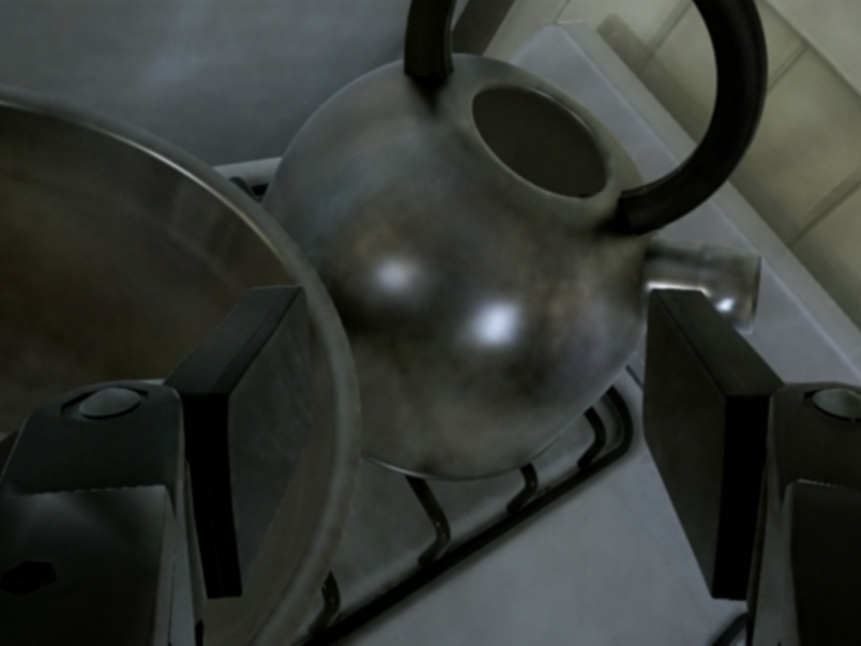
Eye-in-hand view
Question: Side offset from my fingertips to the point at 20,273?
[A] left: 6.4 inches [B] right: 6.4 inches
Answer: A

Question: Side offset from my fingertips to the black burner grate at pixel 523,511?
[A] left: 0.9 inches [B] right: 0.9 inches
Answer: B

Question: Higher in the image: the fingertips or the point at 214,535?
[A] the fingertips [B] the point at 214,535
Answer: A

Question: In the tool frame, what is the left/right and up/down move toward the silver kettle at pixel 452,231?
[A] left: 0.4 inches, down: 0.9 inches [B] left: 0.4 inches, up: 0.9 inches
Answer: A

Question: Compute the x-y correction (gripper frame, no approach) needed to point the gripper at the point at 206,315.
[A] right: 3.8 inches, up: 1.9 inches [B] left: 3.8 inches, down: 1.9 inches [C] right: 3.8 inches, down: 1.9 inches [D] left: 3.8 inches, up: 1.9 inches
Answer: B

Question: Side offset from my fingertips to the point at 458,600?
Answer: left: 0.3 inches

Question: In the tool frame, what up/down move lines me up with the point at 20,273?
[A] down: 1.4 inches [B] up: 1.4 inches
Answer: A

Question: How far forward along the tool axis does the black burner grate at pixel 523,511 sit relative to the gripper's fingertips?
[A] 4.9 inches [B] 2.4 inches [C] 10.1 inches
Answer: C

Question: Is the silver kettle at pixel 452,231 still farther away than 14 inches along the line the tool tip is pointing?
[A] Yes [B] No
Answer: B

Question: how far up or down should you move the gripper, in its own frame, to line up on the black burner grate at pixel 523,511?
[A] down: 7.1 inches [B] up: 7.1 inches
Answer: A

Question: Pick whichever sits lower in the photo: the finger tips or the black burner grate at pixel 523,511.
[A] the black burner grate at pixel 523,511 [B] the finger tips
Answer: A

